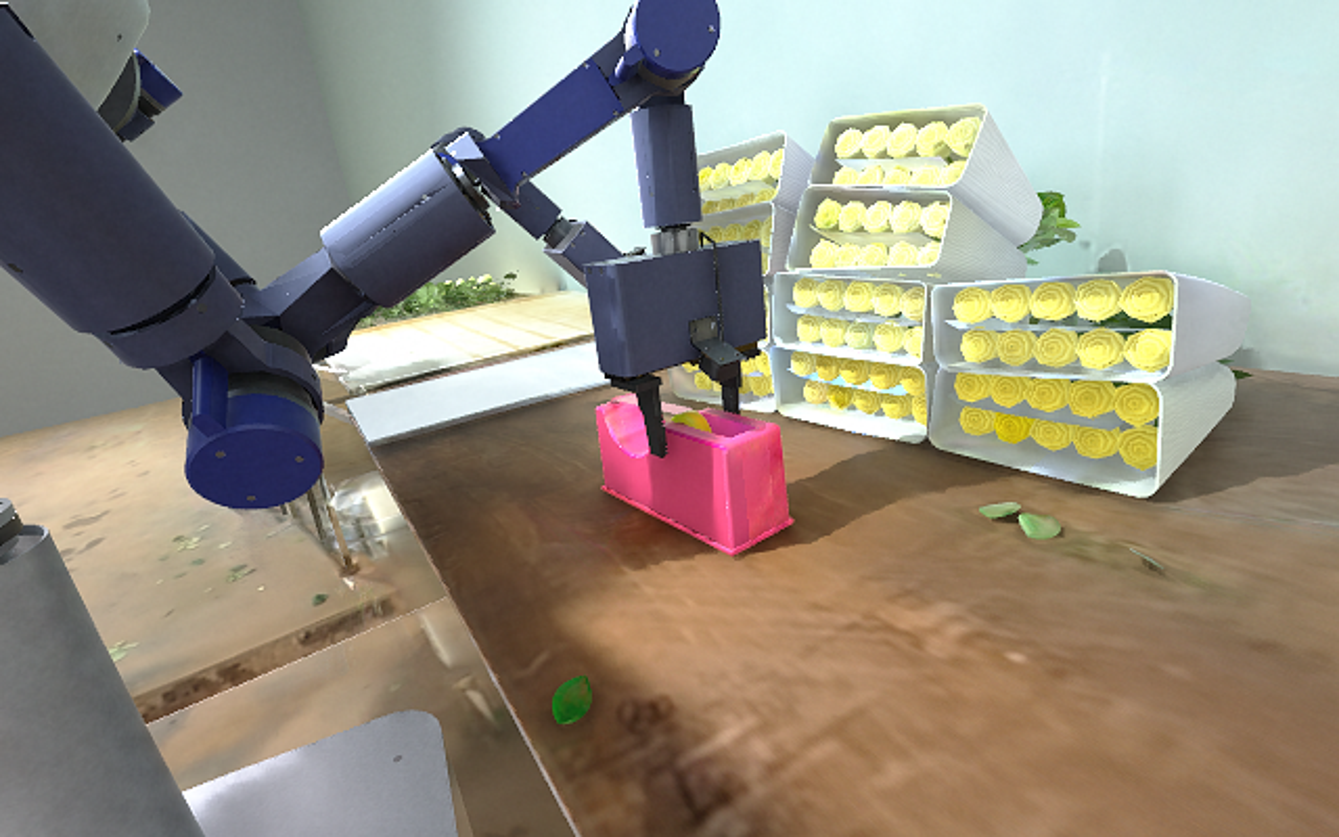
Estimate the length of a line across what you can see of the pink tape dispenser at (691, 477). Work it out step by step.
Physical span: about 10.7 cm
Edge pixels: (679, 528), (708, 408)
Span in pixels = sqrt((708 - 679)^2 + (528 - 408)^2) = 123 px
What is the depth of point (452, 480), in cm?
73.9
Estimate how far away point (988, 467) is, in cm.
59.5
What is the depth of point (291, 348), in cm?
40.8
